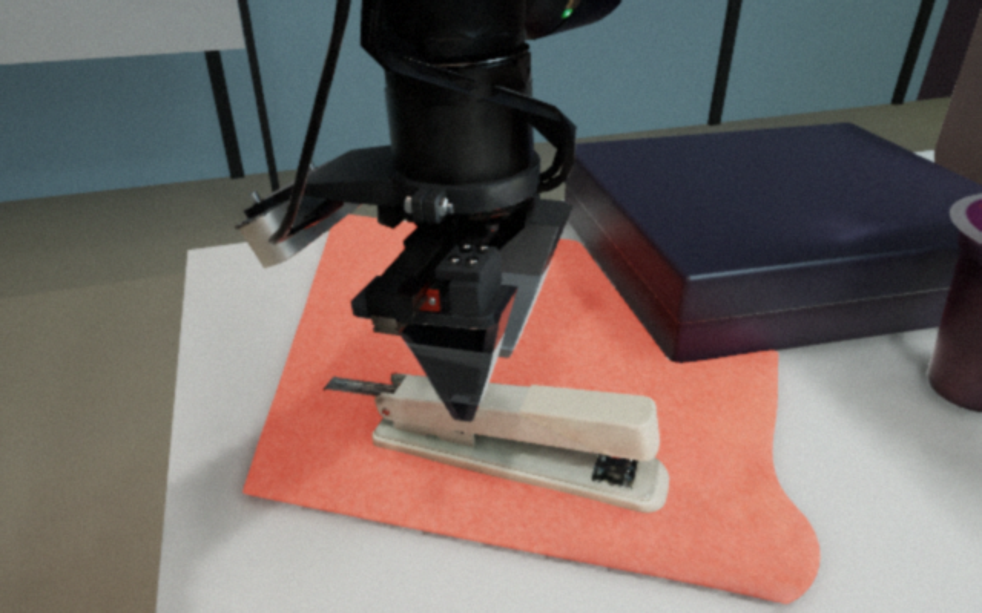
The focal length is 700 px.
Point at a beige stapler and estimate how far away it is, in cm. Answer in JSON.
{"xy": [548, 419], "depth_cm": 35.3}
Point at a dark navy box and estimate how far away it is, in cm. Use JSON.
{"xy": [763, 250], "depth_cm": 45.6}
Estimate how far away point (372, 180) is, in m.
0.283
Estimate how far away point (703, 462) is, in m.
0.385
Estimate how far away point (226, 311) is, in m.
0.526
